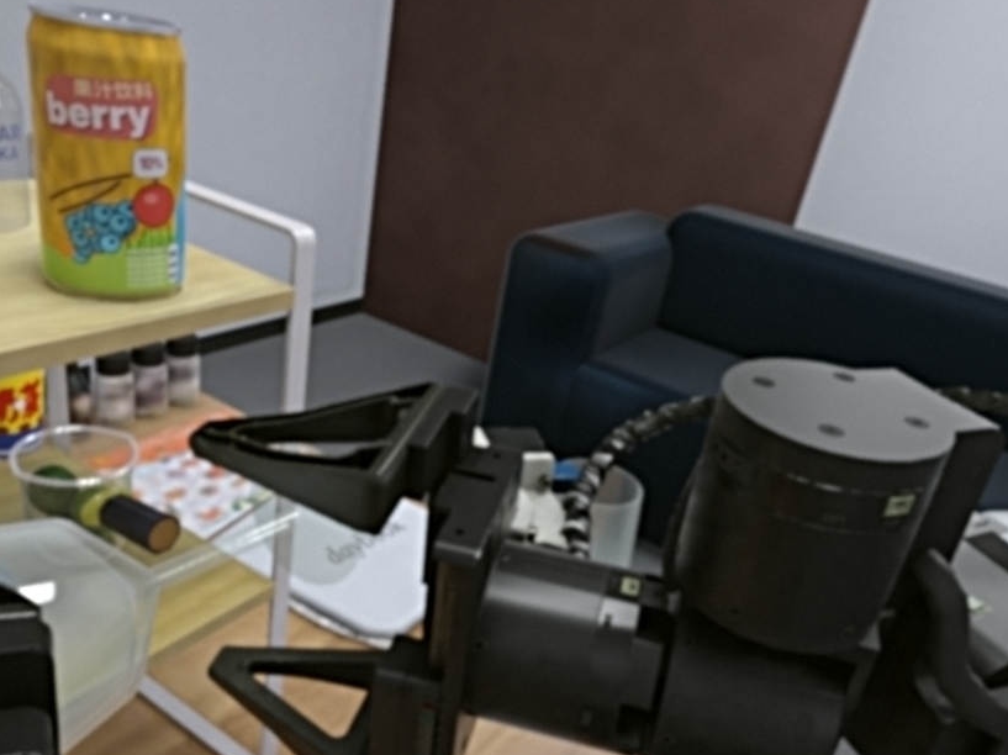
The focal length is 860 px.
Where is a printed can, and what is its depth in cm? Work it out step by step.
Position in the image: (100, 86)
Edge pixels: (105, 8), (105, 300)
Apparent size = 300 - 8 = 292 px
Physical size: about 10.9 cm
Depth = focal length * physical size / apparent size = 860 * 10.9 / 292 = 32.1 cm
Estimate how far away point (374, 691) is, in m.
0.257
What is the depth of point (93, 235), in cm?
33.6
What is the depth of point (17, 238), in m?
0.400
